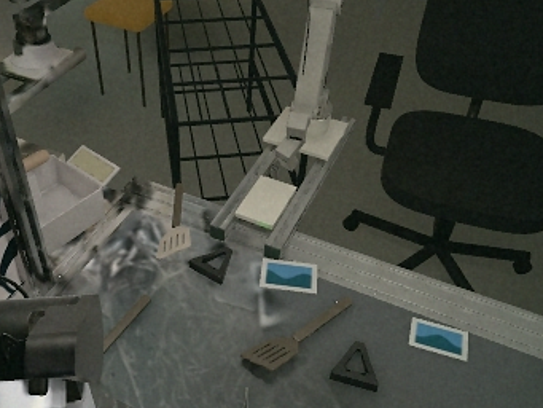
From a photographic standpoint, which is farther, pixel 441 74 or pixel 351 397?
pixel 441 74

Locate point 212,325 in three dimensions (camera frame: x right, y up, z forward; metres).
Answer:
(-0.094, -0.193, 0.910)

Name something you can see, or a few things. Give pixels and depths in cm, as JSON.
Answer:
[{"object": "picture card", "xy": [303, 282], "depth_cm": 98.7}, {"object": "turner", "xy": [287, 345], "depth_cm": 87.7}]

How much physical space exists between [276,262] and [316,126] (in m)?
0.314

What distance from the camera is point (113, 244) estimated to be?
1.021 m

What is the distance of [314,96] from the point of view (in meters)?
1.042

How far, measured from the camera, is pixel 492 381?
2.892ft

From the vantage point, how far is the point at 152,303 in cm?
93.1

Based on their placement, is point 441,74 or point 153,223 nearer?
point 153,223

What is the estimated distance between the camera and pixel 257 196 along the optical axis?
3.592 feet

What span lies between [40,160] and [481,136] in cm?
135.9

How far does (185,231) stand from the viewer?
3.349 ft

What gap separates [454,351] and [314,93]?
482 millimetres

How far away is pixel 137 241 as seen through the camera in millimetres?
1031

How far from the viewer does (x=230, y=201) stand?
3.567ft

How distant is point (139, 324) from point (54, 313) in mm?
544

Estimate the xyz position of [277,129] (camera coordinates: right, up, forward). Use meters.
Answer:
(0.011, 0.153, 1.210)

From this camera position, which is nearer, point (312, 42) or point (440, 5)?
point (312, 42)
